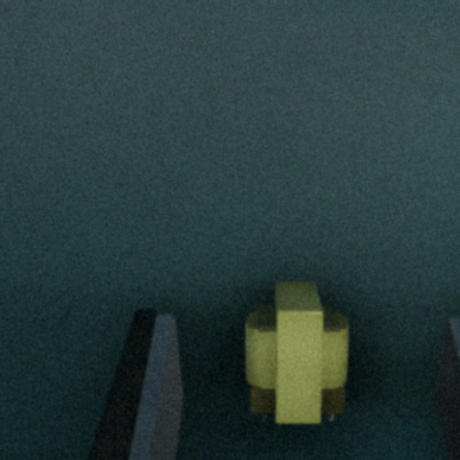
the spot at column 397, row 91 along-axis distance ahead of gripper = 3.7 centimeters
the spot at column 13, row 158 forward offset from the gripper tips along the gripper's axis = 3.1 centimeters
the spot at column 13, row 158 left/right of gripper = left
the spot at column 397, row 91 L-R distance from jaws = 1.8 centimeters right
